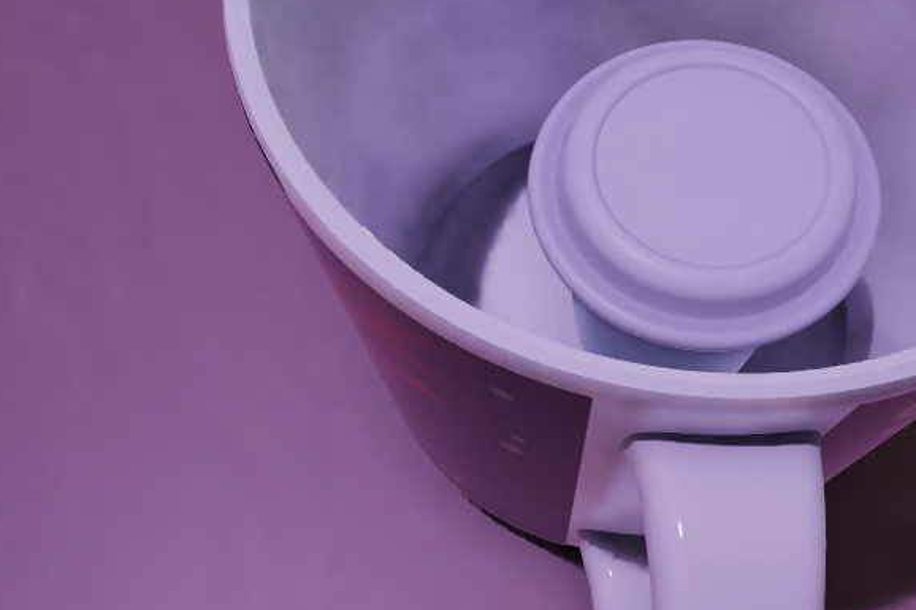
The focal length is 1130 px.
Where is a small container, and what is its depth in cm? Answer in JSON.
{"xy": [687, 259], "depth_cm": 11.5}
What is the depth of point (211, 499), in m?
0.153
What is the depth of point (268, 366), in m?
0.161
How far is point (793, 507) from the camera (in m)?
0.081
